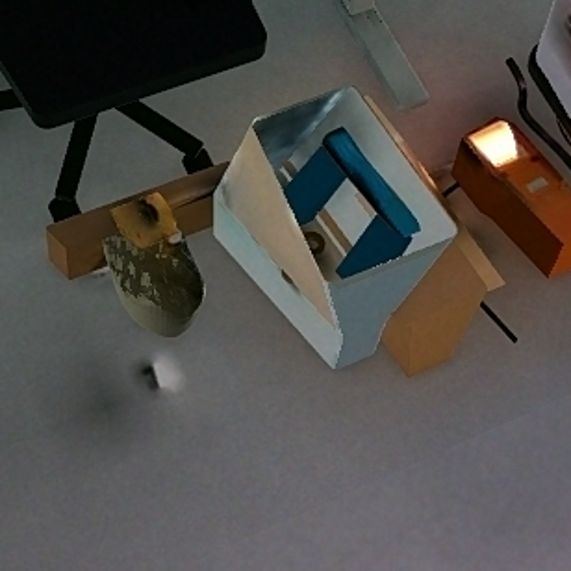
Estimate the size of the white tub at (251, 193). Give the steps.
Real span ≈ 38.1 cm
Edge pixels: (250, 122), (405, 297)
Span in the image = sqrt((405 - 250)^2 + (297 - 122)^2) = 234 px
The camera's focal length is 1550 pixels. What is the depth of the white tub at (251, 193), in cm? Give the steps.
Depth = focal length * real span / span in the image = 1550 * 38.1 / 234 = 252.4 cm
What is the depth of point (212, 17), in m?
2.424
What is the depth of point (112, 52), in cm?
236.2
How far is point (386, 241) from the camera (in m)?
2.526
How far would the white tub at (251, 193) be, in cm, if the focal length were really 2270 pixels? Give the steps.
Depth = focal length * real span / span in the image = 2270 * 38.1 / 234 = 369.6 cm
